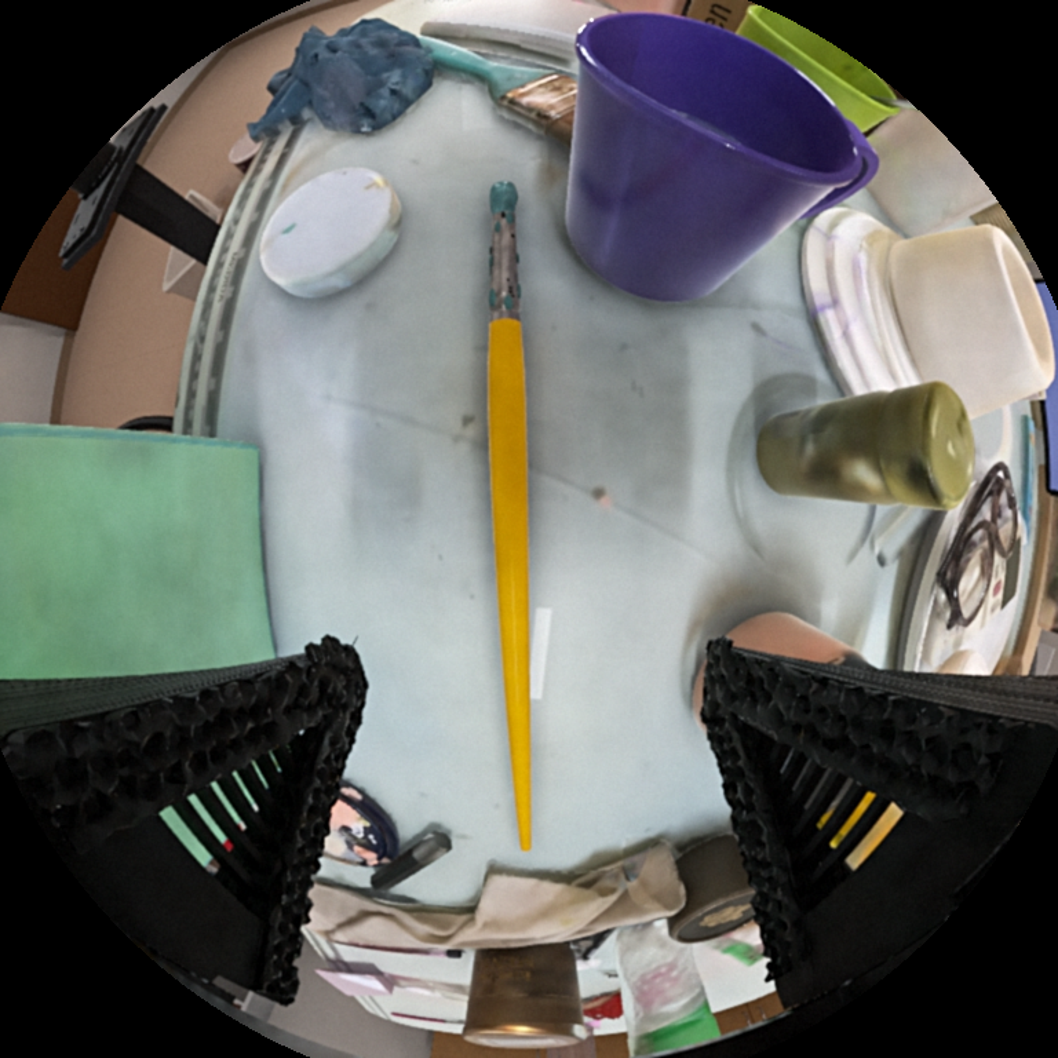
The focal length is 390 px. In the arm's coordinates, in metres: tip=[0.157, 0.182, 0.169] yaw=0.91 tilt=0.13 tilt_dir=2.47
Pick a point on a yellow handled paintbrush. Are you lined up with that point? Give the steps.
Yellow handled paintbrush: at (511, 481)
Where the gripper would land: (530, 590)
Error right in the image ≈ -0.006 m
Error up in the image ≈ 0.044 m
Image right, in the arm's axes = (cos(yaw), sin(yaw)) = (cos(0.91), sin(0.91)) = (0.614, 0.790)
Image up, in the arm's axes = (-sin(yaw), cos(yaw)) = (-0.790, 0.614)
Move = error right * image right + error up * image up = -0.006 * (0.614, 0.790) + 0.044 * (-0.790, 0.614) = (-0.038, 0.022) m
Goal = tip + move = (0.157, 0.182) + (-0.038, 0.022) = (0.119, 0.204) m
Distance to move = sqrt((-0.038)^2 + 0.022^2) = 0.044 m
Lined up (within 0.02 m)? 0.044 >= 0.02, so no
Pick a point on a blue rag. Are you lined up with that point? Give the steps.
Blue rag: at (364, 116)
Where the gripper would land: (530, 590)
Error right in the image ≈ -0.089 m
Error up in the image ≈ 0.248 m
Image right, in the arm's axes = (cos(yaw), sin(yaw)) = (cos(0.91), sin(0.91)) = (0.614, 0.790)
Image up, in the arm's axes = (-sin(yaw), cos(yaw)) = (-0.790, 0.614)
Move = error right * image right + error up * image up = -0.089 * (0.614, 0.790) + 0.248 * (-0.790, 0.614) = (-0.251, 0.082) m
Goal = tip + move = (0.157, 0.182) + (-0.251, 0.082) = (-0.094, 0.264) m
Distance to move = sqrt((-0.251)^2 + 0.082^2) = 0.264 m
Lined up (within 0.02 m)? 0.264 >= 0.02, so no
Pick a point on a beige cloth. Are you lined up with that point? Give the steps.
Beige cloth: at (506, 890)
Where the gripper would land: (530, 590)
Error right in the image ≈ -0.013 m
Error up in the image ≈ -0.193 m
Image right, in the arm's axes = (cos(yaw), sin(yaw)) = (cos(0.91), sin(0.91)) = (0.614, 0.790)
Image up, in the arm's axes = (-sin(yaw), cos(yaw)) = (-0.790, 0.614)
Move = error right * image right + error up * image up = -0.013 * (0.614, 0.790) + (-0.193) * (-0.790, 0.614) = (0.144, -0.129) m
Goal = tip + move = (0.157, 0.182) + (0.144, -0.129) = (0.301, 0.053) m
Distance to move = sqrt(0.144^2 + (-0.129)^2) = 0.193 m
Lined up (within 0.02 m)? 0.193 >= 0.02, so no
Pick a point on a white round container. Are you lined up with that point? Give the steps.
White round container: at (934, 361)
Where the gripper would land: (530, 590)
Error right in the image ≈ 0.193 m
Error up in the image ≈ 0.111 m
Image right, in the arm's axes = (cos(yaw), sin(yaw)) = (cos(0.91), sin(0.91)) = (0.614, 0.790)
Image up, in the arm's axes = (-sin(yaw), cos(yaw)) = (-0.790, 0.614)
Move = error right * image right + error up * image up = 0.193 * (0.614, 0.790) + 0.111 * (-0.790, 0.614) = (0.031, 0.221) m
Goal = tip + move = (0.157, 0.182) + (0.031, 0.221) = (0.188, 0.403) m
Distance to move = sqrt(0.031^2 + 0.221^2) = 0.223 m
Lined up (within 0.02 m)? 0.223 >= 0.02, so no
